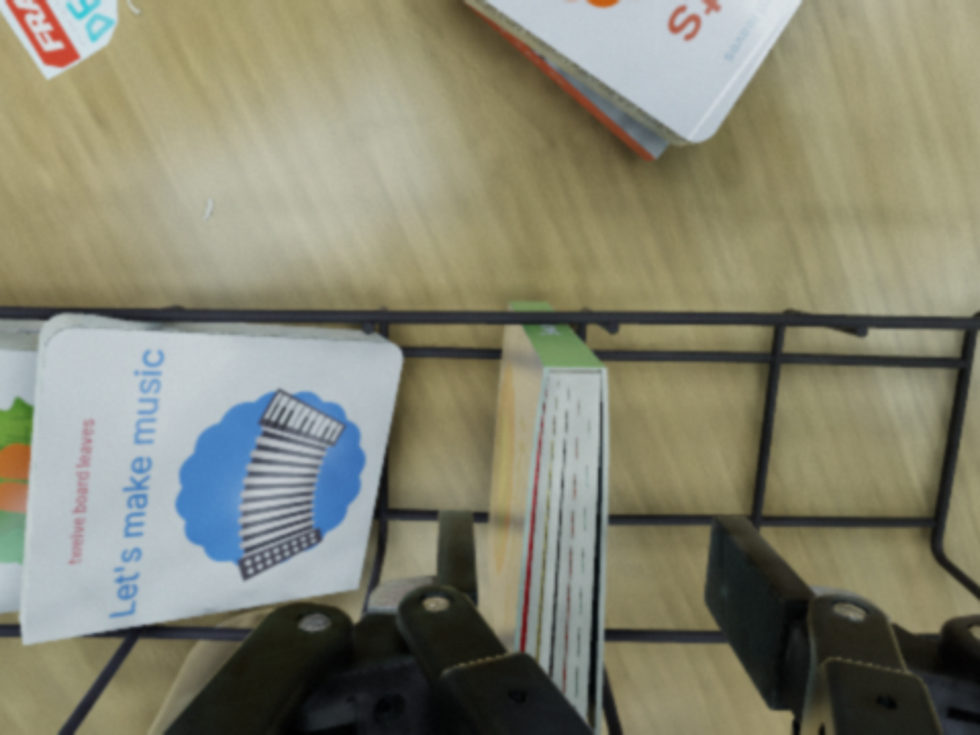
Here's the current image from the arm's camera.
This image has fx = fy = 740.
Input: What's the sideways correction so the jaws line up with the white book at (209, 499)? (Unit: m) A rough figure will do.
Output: For the white book at (209, 499): 0.10 m left.
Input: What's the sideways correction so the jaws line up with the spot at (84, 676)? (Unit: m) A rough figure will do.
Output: For the spot at (84, 676): 0.17 m left.
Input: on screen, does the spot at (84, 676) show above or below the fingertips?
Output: The spot at (84, 676) appears below the fingertips in the photo.
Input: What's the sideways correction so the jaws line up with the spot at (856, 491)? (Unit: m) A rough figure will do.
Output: For the spot at (856, 491): 0.11 m right.
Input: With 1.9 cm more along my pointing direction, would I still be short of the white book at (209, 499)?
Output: yes
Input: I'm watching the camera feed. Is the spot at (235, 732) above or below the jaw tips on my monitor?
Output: The spot at (235, 732) appears below the jaw tips in the image.
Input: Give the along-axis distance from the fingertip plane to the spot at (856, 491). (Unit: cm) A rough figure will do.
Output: Still 9 cm.
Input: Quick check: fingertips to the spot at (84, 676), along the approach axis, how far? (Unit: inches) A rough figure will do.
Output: Approx. 4 in.
